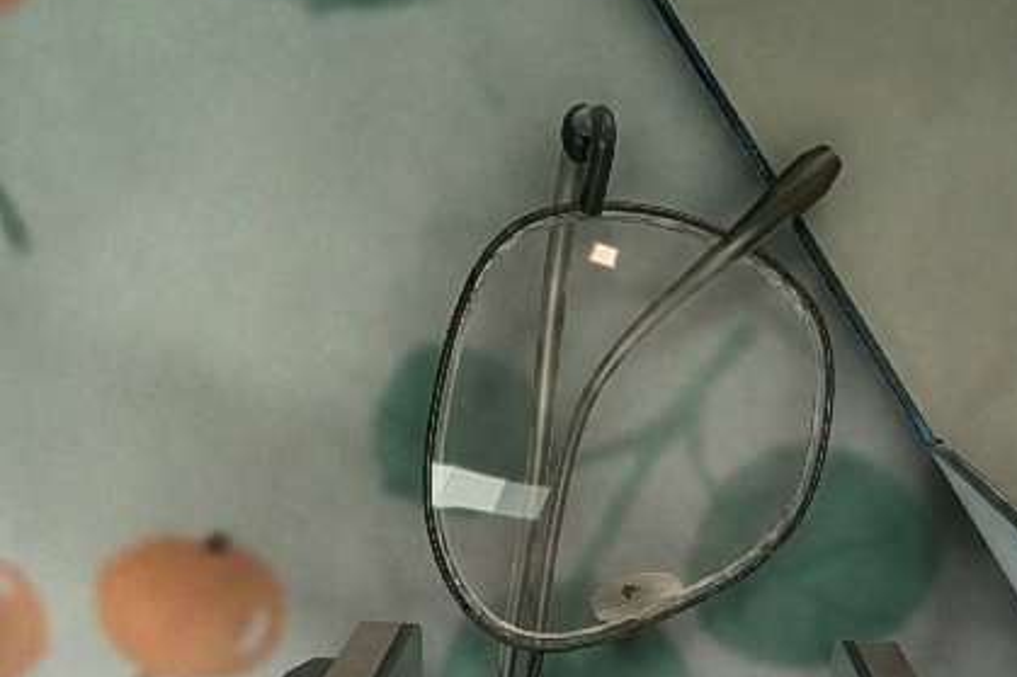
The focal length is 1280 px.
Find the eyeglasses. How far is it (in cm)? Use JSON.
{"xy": [561, 566], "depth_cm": 15.1}
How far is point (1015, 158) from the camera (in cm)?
15.1
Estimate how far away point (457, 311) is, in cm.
13.9
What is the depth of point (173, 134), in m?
0.151
